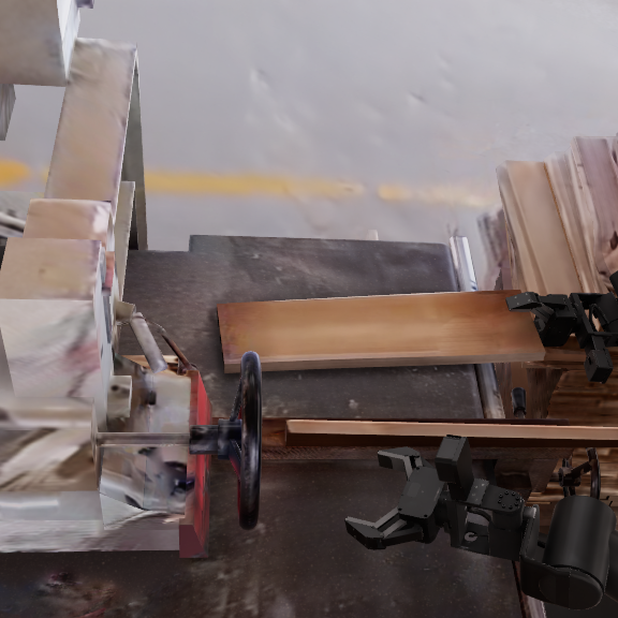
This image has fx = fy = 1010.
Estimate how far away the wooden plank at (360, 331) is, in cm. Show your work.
True span ~ 53.3 cm
Opposite edges: (219, 337), (534, 324)
Span in the image = sqrt((534 - 219)**2 + (337 - 324)**2) = 315 px
Depth = focal length * true span / span in the image = 1010 * 53.3 / 315 = 170.9 cm
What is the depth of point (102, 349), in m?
1.228
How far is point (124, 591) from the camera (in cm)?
134.1
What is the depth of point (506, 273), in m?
2.538
